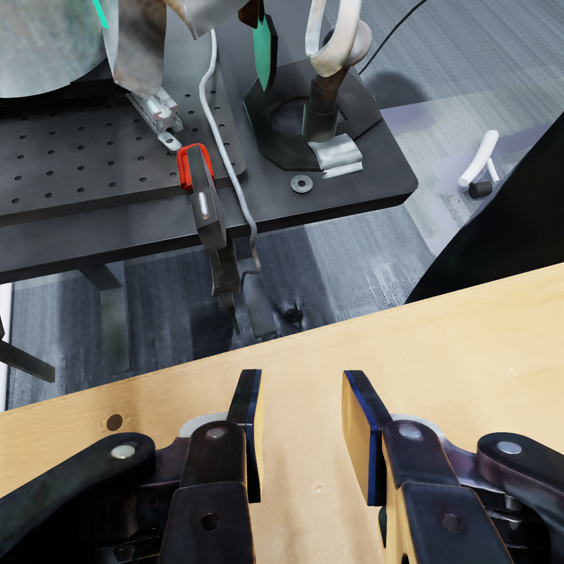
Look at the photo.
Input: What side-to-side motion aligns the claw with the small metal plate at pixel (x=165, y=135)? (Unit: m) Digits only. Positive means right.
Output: -0.111
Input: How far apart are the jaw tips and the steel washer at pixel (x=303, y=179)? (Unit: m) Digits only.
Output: 0.236
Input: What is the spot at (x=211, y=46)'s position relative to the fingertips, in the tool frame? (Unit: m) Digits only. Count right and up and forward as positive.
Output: [-0.084, 0.262, 0.309]
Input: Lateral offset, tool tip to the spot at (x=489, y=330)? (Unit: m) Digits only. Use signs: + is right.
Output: 0.133
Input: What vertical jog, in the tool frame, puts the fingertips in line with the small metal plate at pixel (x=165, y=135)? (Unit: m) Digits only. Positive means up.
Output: 0.143
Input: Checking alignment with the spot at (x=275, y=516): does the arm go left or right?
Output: left
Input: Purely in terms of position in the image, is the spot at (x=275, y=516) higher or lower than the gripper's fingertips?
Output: lower
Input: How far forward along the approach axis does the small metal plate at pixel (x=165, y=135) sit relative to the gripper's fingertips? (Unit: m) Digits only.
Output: 0.217
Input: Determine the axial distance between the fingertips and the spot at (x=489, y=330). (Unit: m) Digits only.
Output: 0.115
